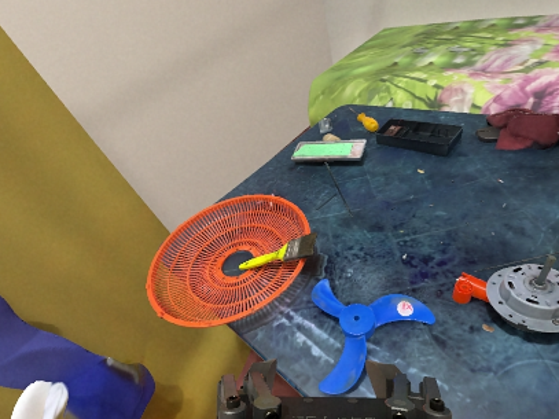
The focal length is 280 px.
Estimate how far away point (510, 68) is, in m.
1.110
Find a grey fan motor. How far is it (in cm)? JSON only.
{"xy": [544, 300], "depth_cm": 31.5}
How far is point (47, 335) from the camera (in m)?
0.531
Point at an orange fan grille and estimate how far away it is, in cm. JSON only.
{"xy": [151, 296], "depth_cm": 49.8}
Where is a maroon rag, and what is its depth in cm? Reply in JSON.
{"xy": [525, 124], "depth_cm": 56.2}
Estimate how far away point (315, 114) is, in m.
1.589
